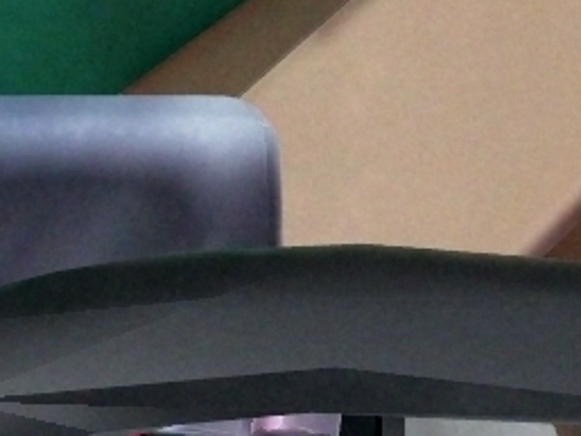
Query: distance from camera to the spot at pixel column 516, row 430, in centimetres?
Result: 16.1
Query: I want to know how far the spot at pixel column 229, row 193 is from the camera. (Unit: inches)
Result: 6.2
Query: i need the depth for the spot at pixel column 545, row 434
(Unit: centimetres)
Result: 16.0
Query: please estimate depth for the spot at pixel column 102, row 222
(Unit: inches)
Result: 6.1
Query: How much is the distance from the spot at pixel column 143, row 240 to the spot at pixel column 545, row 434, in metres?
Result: 0.048
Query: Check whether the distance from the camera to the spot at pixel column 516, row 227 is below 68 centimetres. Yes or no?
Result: yes
